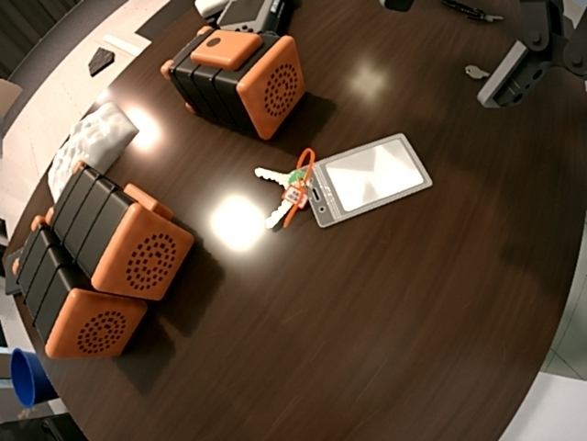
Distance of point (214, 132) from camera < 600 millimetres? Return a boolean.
true
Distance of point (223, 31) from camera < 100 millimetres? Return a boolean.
false
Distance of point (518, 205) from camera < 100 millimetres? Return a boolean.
false
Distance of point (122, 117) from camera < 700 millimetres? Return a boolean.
true
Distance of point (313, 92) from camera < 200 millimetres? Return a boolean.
false
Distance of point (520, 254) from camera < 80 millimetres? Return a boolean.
false
